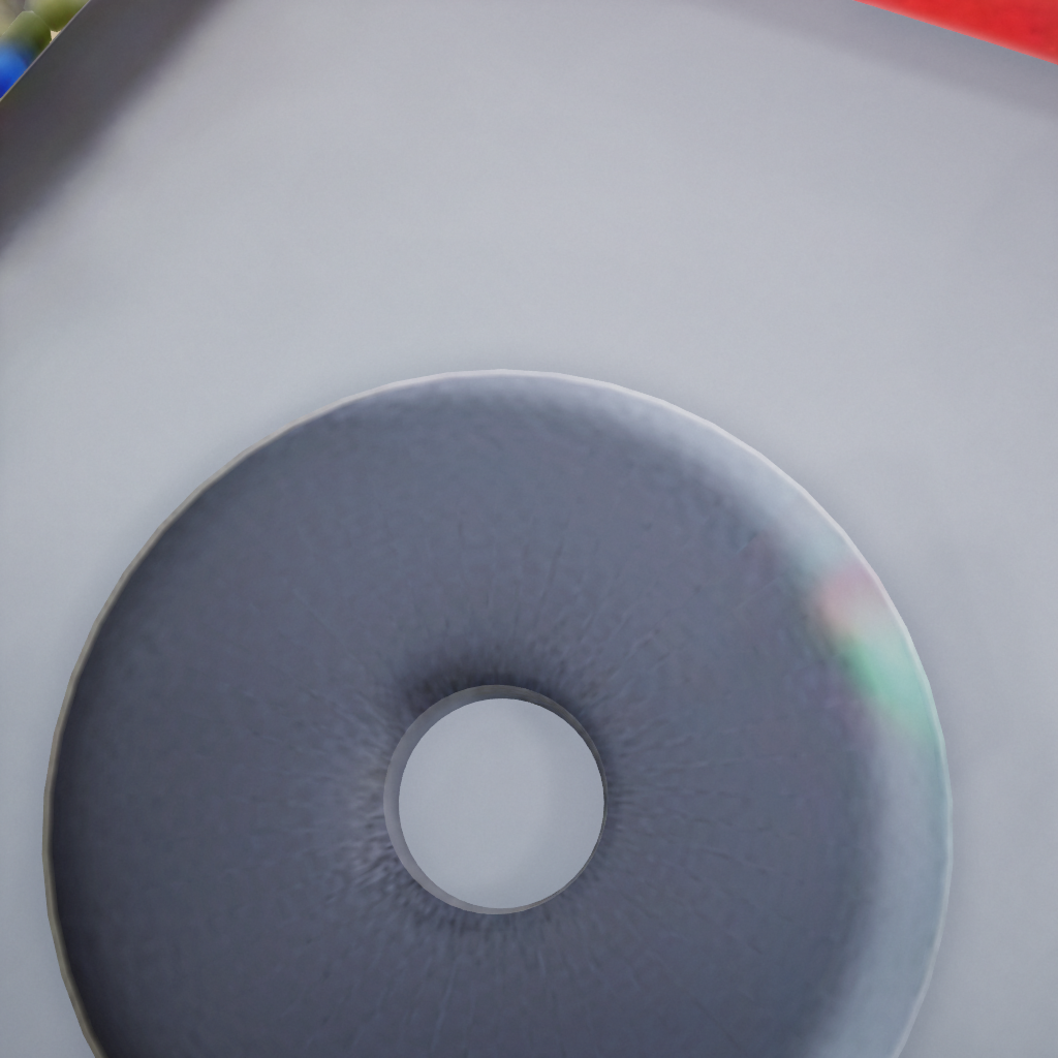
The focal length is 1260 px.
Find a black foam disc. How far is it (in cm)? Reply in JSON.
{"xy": [745, 937], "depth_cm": 8.4}
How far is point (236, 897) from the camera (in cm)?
8.5
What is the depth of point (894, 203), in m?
0.11
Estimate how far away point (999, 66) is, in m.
0.12
